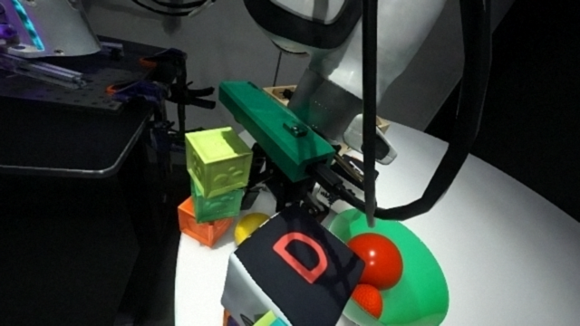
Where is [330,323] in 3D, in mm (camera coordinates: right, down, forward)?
(25, 98, 137)

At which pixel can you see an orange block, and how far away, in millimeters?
[205,236], 311 millimeters

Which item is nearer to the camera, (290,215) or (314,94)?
(290,215)

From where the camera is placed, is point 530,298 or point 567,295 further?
point 567,295

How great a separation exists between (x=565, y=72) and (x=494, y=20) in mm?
366

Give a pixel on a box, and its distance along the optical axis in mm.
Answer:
[273,280], 148 mm

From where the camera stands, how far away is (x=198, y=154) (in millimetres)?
220

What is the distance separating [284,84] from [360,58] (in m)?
1.15

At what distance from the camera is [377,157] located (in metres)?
0.24

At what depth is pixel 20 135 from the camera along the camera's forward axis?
0.32 metres

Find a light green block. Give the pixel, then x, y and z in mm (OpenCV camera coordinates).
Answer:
(216, 148), at (-77, -15, 235)

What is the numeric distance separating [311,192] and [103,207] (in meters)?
1.26

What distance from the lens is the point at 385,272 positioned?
27.9 centimetres

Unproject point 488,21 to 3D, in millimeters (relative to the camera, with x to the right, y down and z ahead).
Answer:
(49, -35, 55)

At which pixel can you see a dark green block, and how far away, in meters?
(217, 204), 0.274 meters

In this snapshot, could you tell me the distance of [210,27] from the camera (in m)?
1.13

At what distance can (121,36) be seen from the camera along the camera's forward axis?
1.18 metres

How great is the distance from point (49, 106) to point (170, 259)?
81.1cm

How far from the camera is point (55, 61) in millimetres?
478

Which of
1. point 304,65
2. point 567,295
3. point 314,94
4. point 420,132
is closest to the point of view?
point 314,94

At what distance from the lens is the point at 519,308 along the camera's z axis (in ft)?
1.19
